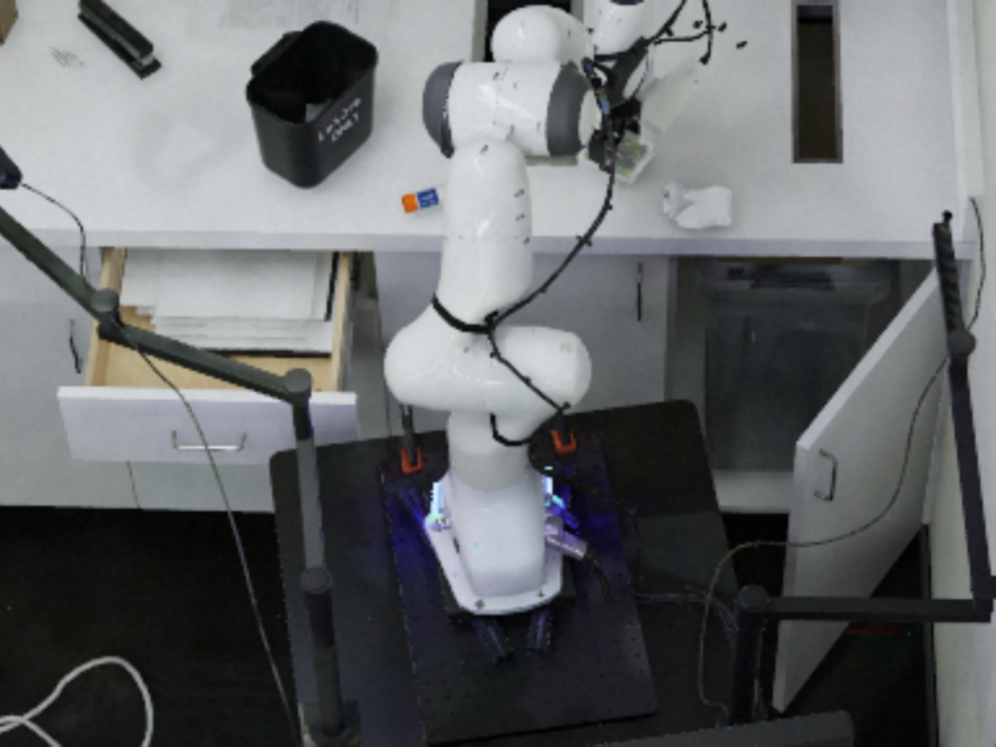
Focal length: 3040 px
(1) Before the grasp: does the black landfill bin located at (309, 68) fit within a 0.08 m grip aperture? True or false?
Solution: False.
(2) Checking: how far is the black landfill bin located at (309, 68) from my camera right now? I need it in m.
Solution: 4.43 m.
